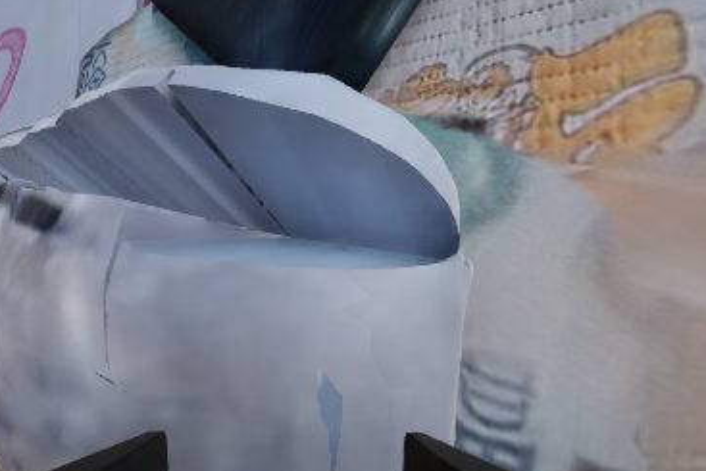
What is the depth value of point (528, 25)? Depth: 21.7 cm.
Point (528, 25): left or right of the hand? Right.
